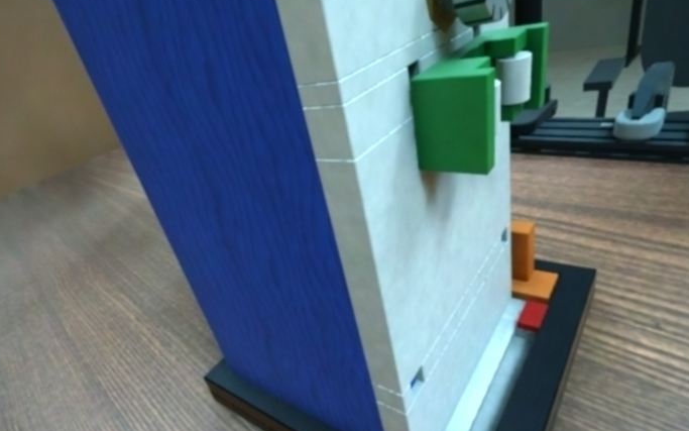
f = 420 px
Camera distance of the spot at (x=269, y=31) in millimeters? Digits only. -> 94
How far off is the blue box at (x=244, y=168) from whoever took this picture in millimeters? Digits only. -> 123
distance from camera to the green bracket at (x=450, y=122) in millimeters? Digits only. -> 113
